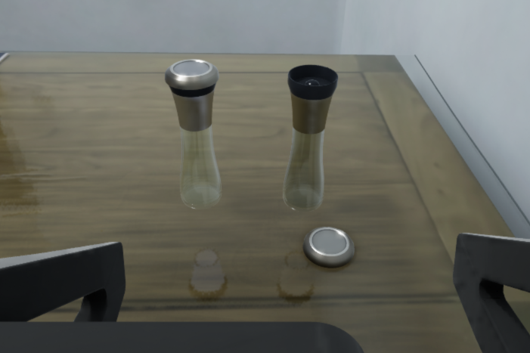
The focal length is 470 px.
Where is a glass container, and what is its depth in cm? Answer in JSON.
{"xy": [319, 88], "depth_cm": 52.7}
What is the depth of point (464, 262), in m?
0.118
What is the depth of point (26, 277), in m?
0.078
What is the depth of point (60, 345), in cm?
4.4
